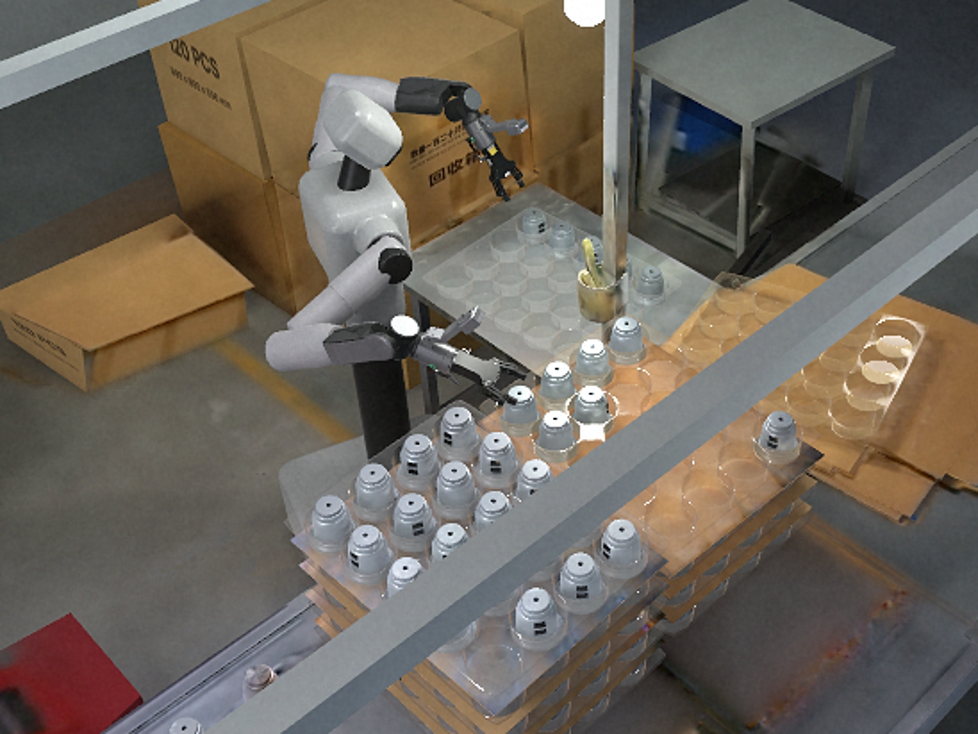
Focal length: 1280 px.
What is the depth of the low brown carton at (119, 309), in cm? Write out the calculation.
Actual size ~ 77.2 cm
Opposite edges: (26, 351), (228, 262)
Size in the image = sqrt((228 - 26)**2 + (351 - 262)**2) = 221 px
Distance from the camera = focal length * actual size / size in the image = 1280 * 77.2 / 221 = 447.1 cm
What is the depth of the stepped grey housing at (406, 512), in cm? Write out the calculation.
Actual size ~ 7.9 cm
Opposite edges: (400, 498), (419, 537)
Size in the image = sqrt((419 - 400)**2 + (537 - 498)**2) = 43 px
Distance from the camera = focal length * actual size / size in the image = 1280 * 7.9 / 43 = 235.2 cm
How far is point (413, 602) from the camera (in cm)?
100.7
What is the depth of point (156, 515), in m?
3.918
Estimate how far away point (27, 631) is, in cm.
360.3
